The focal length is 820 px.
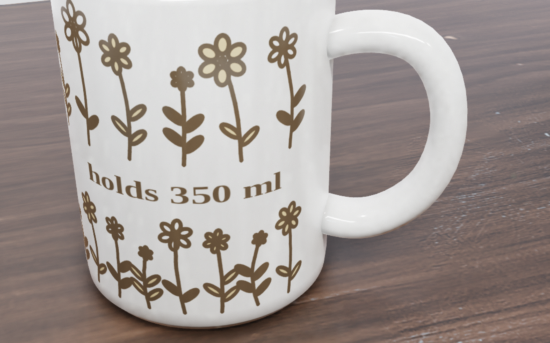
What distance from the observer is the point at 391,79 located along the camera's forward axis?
1.483 feet

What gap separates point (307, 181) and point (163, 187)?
0.05 m

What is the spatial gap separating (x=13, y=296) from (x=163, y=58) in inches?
4.56

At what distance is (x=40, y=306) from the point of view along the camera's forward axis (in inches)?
11.00

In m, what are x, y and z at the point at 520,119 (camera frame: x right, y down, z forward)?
(0.122, -0.026, 0.408)

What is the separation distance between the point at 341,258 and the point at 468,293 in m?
0.05

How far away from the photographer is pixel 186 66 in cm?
22.0

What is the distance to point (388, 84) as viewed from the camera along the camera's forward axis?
446 mm

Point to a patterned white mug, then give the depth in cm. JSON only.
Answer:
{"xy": [209, 241], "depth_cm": 24.8}

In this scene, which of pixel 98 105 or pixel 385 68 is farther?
pixel 385 68

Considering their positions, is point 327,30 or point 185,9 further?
point 327,30

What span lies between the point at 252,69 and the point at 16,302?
12.4cm

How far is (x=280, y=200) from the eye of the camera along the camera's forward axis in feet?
0.82

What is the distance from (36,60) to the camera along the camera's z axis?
0.47 meters

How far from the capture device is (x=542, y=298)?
11.15 inches

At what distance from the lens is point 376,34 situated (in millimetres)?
241

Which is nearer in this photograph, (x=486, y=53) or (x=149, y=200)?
(x=149, y=200)

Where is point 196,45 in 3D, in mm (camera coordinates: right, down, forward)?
(-21, -33, 217)
